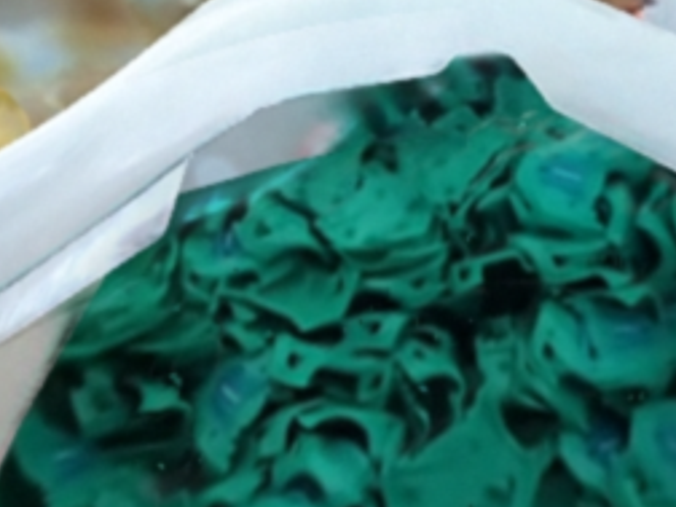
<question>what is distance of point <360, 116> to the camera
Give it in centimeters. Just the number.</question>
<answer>43.3</answer>
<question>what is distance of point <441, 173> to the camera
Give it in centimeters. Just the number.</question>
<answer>40.7</answer>
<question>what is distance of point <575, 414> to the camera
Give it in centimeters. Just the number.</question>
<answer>33.6</answer>
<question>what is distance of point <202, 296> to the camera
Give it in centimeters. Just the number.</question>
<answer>39.0</answer>
